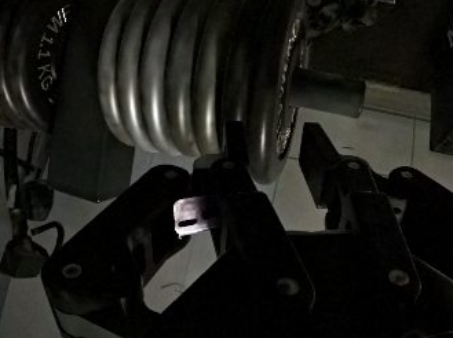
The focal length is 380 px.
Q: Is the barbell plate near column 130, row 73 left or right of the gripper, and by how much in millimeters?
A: Left by 72 mm.
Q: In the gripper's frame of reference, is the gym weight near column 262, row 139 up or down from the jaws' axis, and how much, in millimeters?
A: Down by 11 mm.
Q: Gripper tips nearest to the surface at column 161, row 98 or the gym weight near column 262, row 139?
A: The gym weight near column 262, row 139.
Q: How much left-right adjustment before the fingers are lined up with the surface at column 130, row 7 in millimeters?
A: Left by 75 mm.
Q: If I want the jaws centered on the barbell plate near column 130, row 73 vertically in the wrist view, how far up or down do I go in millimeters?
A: Up by 15 mm.
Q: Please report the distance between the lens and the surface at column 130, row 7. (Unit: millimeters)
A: 219 mm.
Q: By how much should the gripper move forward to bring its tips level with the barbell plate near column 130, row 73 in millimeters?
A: 55 mm.
